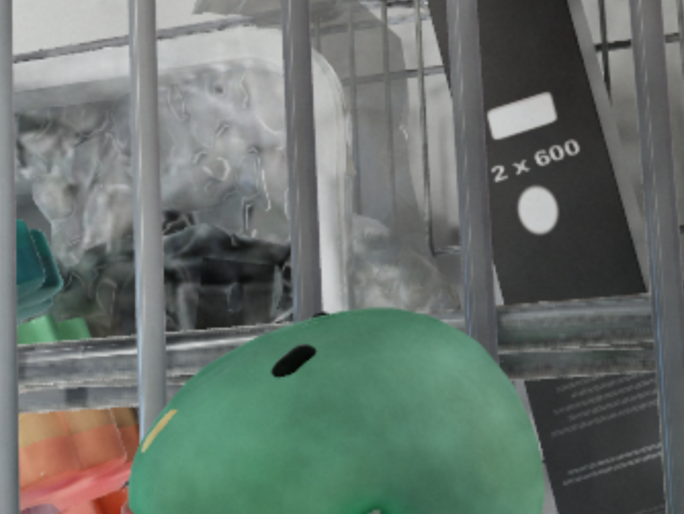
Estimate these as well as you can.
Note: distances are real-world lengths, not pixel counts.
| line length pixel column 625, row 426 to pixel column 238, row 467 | 52 cm |
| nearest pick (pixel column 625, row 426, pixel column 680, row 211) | Pixel column 625, row 426 |
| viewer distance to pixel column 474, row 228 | 16 cm |
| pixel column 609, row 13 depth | 89 cm |
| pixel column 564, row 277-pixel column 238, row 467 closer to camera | Pixel column 238, row 467 |
